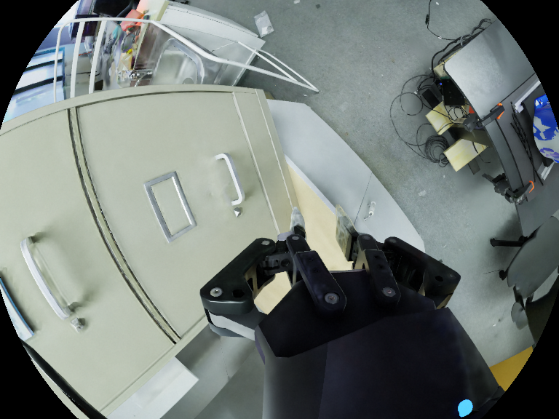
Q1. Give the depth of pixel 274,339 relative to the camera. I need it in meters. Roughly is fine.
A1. 0.06

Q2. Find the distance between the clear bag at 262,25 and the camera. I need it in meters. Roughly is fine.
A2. 1.10

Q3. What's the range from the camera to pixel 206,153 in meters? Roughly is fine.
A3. 0.31

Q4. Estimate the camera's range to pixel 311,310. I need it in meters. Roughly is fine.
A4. 0.07

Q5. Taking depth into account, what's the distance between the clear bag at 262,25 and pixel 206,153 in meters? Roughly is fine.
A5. 1.57

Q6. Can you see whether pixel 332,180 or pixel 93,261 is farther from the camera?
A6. pixel 332,180

